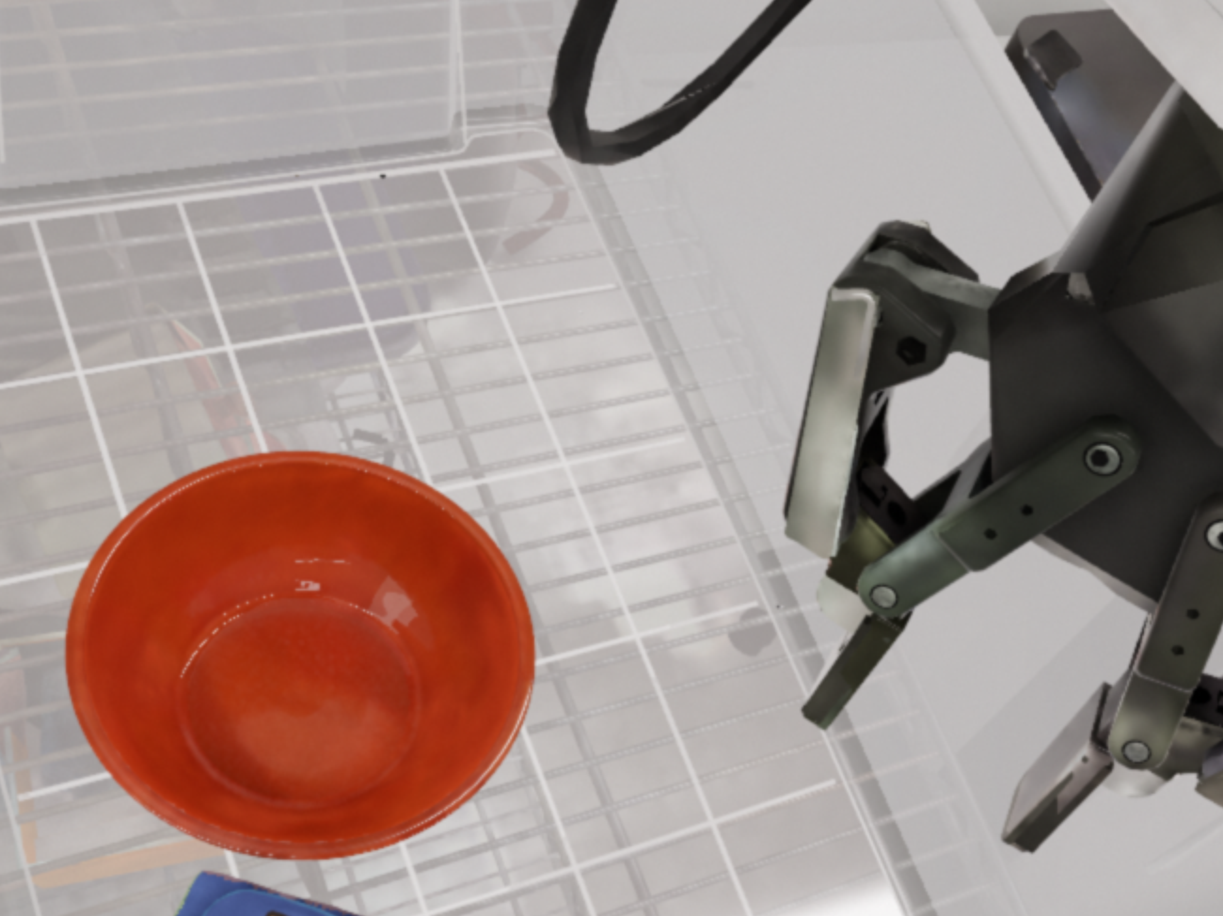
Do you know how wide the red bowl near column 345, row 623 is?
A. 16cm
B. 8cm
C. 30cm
A. 16cm
